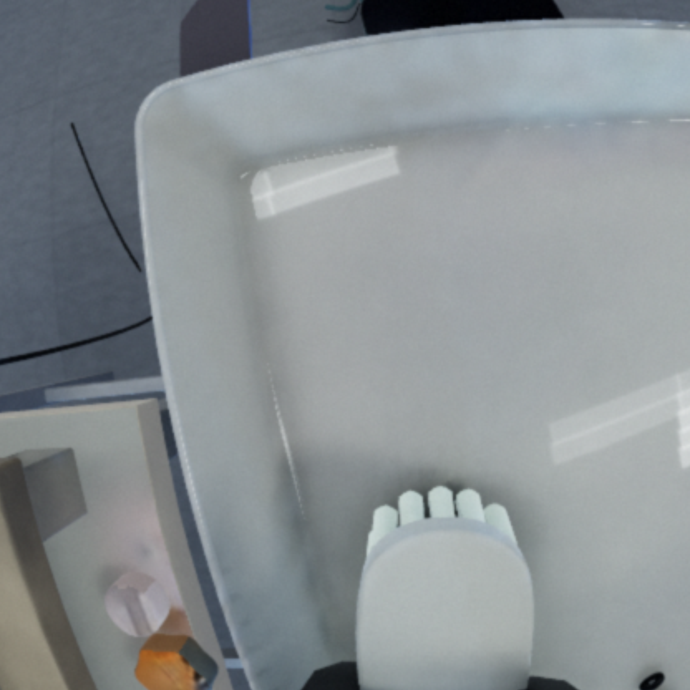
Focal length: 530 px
Depth reading at the spot at pixel (223,458)?
0.11 m.

In this picture, how far from the camera is the spot at pixel (524,203)?
0.12 m.

What's the camera's distance to the spot at pixel (325,329)?
0.13 m.

Can you tell how far the spot at pixel (284,473) is from the camera?
0.13 m.

Distance, the spot at pixel (223,458) to the spot at pixel (524,203)?
0.09 m.

What's the depth of the spot at pixel (141,130) in this frame?
0.10 m.

depth of the spot at pixel (176,218)
0.11 m.

